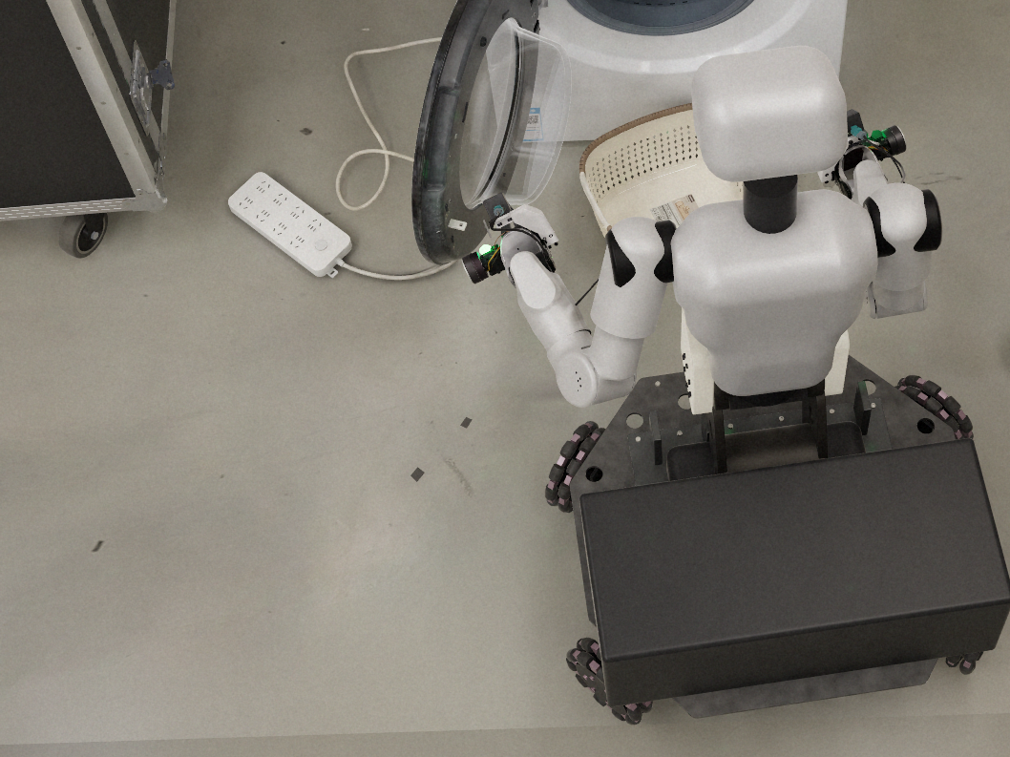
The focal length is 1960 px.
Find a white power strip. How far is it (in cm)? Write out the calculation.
Pixel: (310, 252)
Opposite edges: (276, 246), (307, 204)
Apparent size = √((307 - 276)² + (246 - 204)²) = 52 px
True size ≈ 9.2 cm
Depth = focal length × true size / apparent size = 1960 × 9.2 / 52 = 346.8 cm
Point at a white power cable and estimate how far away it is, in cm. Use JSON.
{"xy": [361, 106], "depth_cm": 355.4}
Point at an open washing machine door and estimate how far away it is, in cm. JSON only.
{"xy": [473, 117], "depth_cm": 284.7}
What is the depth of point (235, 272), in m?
3.407
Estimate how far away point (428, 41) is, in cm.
364.5
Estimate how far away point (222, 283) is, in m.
3.395
